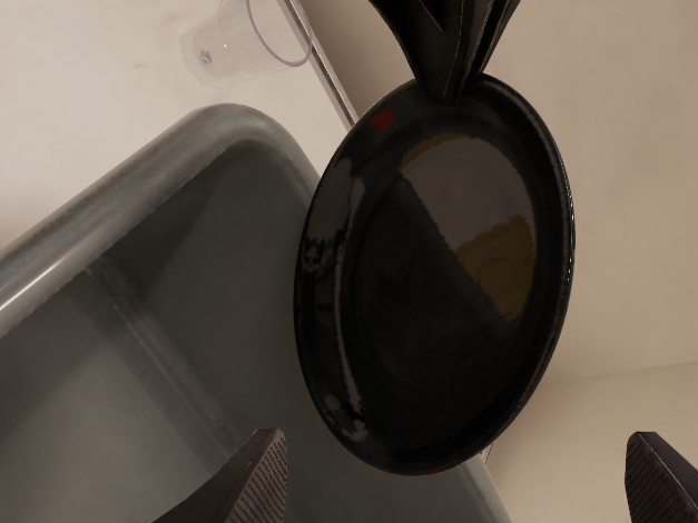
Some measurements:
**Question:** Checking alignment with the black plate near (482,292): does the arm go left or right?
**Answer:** Horizontally, the black plate near (482,292) is offset from the gripper to the right.

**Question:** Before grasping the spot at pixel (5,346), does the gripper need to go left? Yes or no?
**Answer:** yes

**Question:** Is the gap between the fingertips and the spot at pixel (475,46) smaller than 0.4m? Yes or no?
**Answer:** yes

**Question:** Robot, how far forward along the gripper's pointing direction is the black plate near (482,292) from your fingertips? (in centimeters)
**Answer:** Looking down the gripper's axis, the fingertips are behind the black plate near (482,292) by 13.2cm.

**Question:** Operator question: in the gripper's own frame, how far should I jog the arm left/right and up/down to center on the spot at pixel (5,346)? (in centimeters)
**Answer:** To center the spot at pixel (5,346) on the tool axis, the gripper moves 21.9cm left and 4.1cm down.

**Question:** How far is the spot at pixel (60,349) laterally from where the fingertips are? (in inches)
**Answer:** To line the gripper up with the spot at pixel (60,349), it needs to move 8.0in left.

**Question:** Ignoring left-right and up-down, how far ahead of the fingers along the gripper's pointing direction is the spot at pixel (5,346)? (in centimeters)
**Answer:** The spot at pixel (5,346) lies ahead of the gripper tips, along the gripper axis, by 23.4cm.

